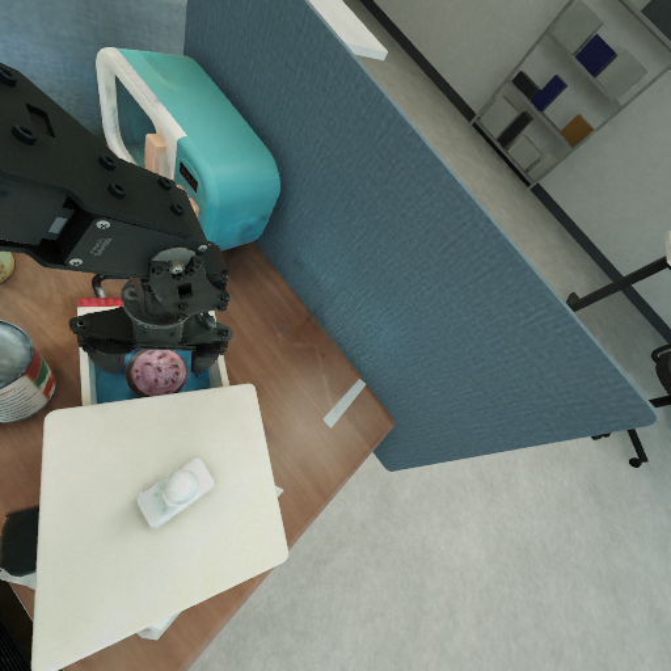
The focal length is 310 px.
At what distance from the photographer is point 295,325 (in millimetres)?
469

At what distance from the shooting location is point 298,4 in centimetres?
30.1

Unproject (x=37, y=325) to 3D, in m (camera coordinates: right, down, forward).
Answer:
(-0.306, -0.010, 0.322)

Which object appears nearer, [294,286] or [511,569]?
[294,286]

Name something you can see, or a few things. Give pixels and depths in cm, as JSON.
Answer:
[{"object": "drawer cabinet", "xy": [95, 527], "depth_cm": 20.3}]

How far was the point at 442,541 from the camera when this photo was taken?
1.149 meters

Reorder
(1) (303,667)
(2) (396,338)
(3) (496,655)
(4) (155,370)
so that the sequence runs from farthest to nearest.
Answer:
(3) (496,655)
(1) (303,667)
(2) (396,338)
(4) (155,370)

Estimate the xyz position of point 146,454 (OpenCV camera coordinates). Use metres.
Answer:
(-0.141, 0.088, 0.232)

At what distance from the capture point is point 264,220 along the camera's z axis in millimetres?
439

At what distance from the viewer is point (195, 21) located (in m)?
0.391

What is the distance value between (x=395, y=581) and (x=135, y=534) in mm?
1088

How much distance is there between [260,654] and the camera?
784 mm

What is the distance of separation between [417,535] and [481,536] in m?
0.321

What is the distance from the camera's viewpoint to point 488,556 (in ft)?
3.972

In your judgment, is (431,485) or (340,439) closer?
(340,439)

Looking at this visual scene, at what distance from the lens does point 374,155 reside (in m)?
0.318

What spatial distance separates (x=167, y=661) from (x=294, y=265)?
44.1 cm

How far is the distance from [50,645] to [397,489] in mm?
1133
